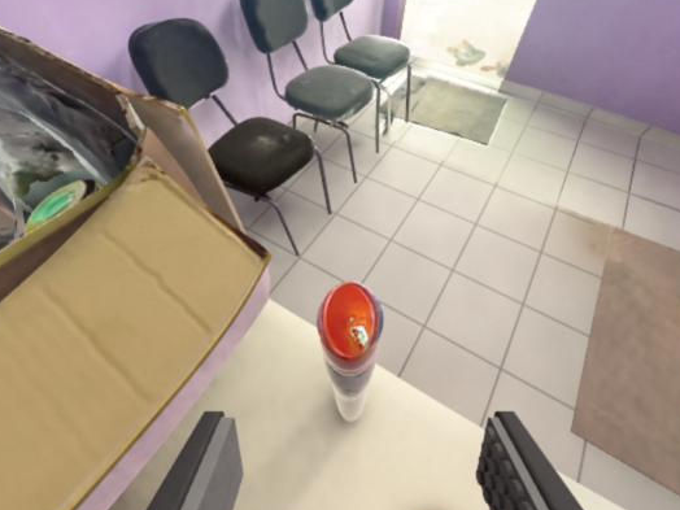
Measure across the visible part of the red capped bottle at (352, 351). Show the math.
Actual size ≈ 2.8 cm
Endpoints: (323, 351), (377, 351)
Size in the image = 377 − 323 = 54 px
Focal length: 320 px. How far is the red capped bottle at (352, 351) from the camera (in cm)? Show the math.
Distance from the camera = focal length × actual size / size in the image = 320 × 2.8 / 54 = 16.6 cm
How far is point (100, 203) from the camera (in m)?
0.189
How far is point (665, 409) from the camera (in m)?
1.210
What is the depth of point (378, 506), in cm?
26.9
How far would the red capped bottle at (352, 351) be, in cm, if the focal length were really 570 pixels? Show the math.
Distance from the camera = focal length × actual size / size in the image = 570 × 2.8 / 54 = 29.6 cm
